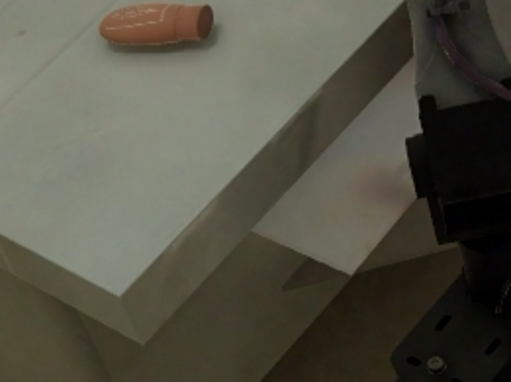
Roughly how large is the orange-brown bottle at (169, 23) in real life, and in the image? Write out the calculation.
Real span ≈ 10.2 cm
Endpoints: (100, 23), (213, 23)
Apparent span = 213 − 100 = 113 px
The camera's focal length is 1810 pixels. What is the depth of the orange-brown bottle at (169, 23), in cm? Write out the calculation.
Depth = focal length × real span ÷ apparent span = 1810 × 10.2 ÷ 113 = 163.4 cm
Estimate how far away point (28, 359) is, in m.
1.651
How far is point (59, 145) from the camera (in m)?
1.502
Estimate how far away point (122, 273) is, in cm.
136.8
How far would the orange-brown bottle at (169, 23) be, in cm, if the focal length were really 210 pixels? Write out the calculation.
Depth = focal length × real span ÷ apparent span = 210 × 10.2 ÷ 113 = 19.0 cm
